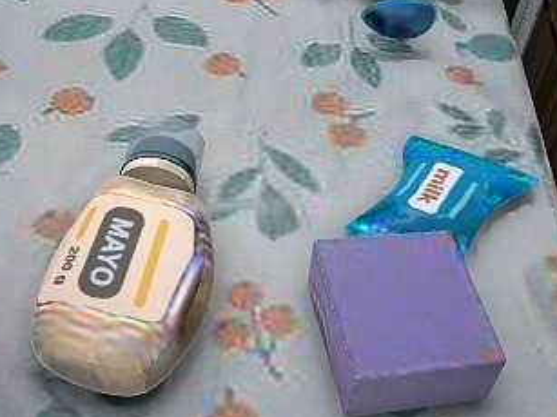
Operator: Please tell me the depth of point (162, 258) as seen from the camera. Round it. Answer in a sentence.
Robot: It's about 42 centimeters away.
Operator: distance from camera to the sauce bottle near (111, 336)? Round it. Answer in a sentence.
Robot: The camera is 39 centimeters from the sauce bottle near (111, 336).
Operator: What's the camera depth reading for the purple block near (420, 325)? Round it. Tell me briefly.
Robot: About 40 centimeters from the camera.
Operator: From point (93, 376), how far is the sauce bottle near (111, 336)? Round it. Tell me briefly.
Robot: Roughly 2 centimeters in a straight line.
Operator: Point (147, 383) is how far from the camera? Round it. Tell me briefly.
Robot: Looks like 39 centimeters.
